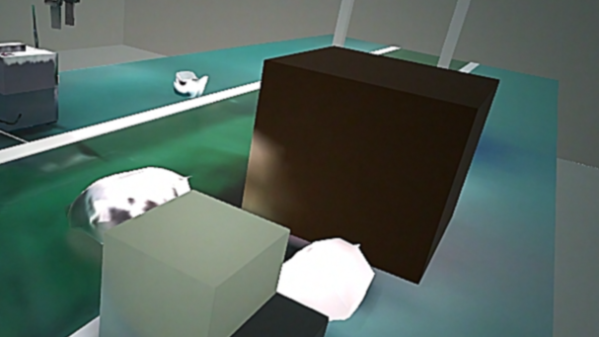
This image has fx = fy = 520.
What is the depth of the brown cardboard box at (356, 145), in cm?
75.0
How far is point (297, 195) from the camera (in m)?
0.799
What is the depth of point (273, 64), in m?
0.751
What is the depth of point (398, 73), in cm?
79.0
